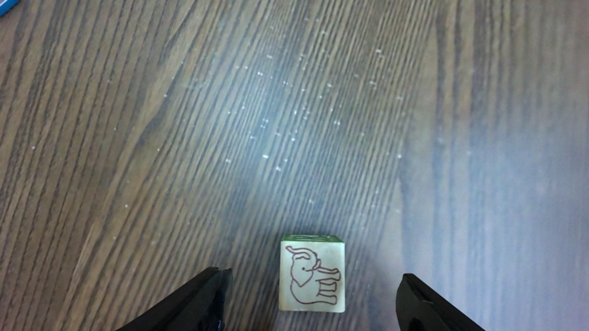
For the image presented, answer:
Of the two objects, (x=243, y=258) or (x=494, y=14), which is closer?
(x=243, y=258)

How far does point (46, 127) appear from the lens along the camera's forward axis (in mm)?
164

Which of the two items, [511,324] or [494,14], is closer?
[511,324]

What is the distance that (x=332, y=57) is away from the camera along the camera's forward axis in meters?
0.17

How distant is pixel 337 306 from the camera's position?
0.384 ft

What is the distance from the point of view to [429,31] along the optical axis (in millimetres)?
170

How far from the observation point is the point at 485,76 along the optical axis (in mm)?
165

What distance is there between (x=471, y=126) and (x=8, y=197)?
11.07 inches

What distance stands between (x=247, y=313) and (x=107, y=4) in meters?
0.22

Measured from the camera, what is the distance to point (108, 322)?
0.480 feet

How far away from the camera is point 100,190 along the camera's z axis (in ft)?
0.52

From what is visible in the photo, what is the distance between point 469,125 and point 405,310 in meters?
0.13

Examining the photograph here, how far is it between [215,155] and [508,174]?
17.4cm

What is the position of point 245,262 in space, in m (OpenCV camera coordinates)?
(-0.028, 0.055, 0.150)

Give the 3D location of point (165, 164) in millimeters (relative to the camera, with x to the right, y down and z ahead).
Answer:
(-78, -1, 159)

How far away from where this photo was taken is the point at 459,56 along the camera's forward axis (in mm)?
167
